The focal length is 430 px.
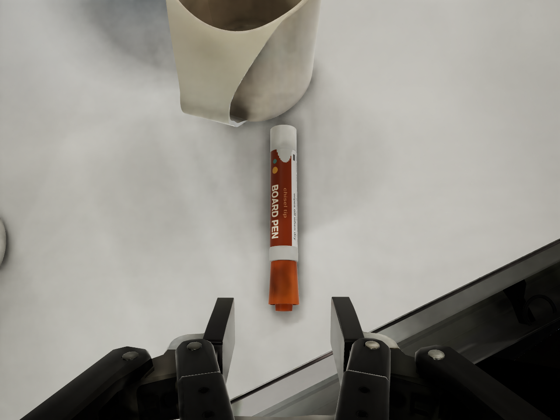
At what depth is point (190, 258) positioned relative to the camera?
274mm

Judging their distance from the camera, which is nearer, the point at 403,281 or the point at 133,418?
the point at 133,418

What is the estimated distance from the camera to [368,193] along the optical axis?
0.932 feet

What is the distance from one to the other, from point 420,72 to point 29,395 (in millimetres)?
327

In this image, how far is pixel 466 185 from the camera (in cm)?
28.5

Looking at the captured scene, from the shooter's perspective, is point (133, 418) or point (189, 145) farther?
point (189, 145)

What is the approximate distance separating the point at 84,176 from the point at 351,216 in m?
0.179

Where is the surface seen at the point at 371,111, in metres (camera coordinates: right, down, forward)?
(0.063, -0.068, 0.297)

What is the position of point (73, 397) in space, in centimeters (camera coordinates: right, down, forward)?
(-5.3, 4.8, 11.0)

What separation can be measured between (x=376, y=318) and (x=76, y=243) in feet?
0.643

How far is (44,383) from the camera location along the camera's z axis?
0.258 m

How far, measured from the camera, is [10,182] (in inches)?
11.23

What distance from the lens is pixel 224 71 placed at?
20.8 cm

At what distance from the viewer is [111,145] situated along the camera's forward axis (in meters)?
0.291

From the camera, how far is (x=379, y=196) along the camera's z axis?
28.3 centimetres

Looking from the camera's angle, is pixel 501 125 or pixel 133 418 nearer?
pixel 133 418

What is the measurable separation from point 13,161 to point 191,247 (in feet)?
0.444
